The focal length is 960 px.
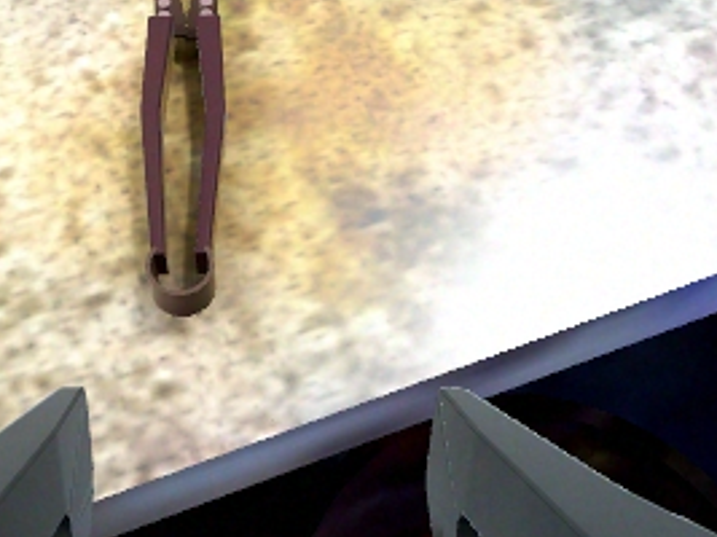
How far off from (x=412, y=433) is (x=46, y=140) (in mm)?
437

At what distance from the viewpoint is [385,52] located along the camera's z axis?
0.762 feet

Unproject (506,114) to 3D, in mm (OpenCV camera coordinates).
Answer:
(33, -35, 226)

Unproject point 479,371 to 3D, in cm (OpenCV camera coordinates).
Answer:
(2.5, 2.2, 20.5)

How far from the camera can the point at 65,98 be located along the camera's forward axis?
21.9 cm

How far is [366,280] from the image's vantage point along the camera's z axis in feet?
0.667

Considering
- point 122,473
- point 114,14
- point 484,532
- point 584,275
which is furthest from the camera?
point 114,14

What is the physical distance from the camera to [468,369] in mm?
200

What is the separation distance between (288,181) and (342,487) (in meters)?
0.410

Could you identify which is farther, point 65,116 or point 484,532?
point 65,116

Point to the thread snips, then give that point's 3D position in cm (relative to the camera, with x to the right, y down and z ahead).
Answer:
(162, 44), at (-4.4, -5.1, 21.5)

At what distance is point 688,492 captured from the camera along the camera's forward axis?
2.040 feet

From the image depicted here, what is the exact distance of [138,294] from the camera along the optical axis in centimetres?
19.7

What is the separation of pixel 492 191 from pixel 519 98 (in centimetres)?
2.7

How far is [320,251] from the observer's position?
206 millimetres

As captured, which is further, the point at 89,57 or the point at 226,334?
the point at 89,57

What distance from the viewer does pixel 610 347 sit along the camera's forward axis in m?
0.231

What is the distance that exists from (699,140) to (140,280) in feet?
0.419
